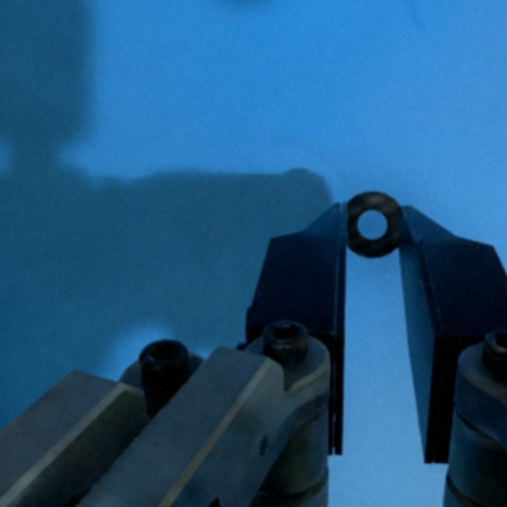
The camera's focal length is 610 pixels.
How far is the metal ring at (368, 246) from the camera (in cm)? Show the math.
Actual span: about 1.5 cm
Edge pixels: (371, 258), (373, 190)
Span in pixels = sqrt((373 - 371)^2 + (258 - 190)^2) = 68 px
Depth = focal length * actual span / span in pixels = 610 * 1.5 / 68 = 13.5 cm
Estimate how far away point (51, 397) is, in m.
0.05
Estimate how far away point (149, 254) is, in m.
0.17
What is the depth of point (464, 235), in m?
0.16
